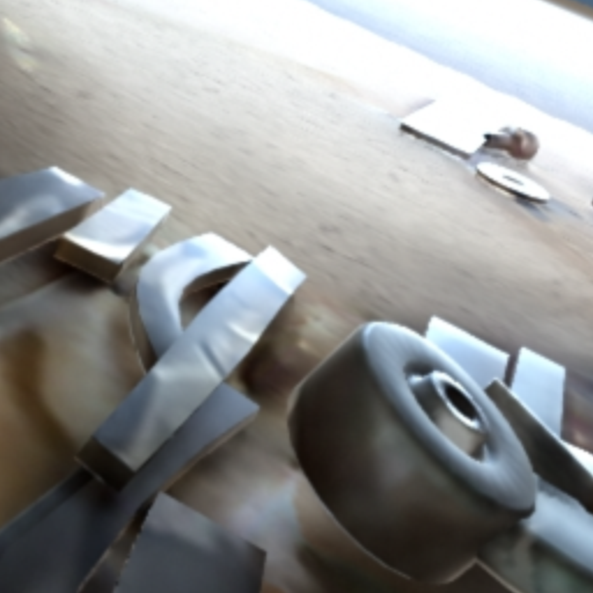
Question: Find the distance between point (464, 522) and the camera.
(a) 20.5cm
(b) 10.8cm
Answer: a

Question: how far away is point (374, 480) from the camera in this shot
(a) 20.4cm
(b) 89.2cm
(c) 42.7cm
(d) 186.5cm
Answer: a

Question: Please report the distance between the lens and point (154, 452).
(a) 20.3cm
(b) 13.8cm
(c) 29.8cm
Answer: a

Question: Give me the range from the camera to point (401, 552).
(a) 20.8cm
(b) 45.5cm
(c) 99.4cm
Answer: a

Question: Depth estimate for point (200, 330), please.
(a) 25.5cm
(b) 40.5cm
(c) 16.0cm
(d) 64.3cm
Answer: a

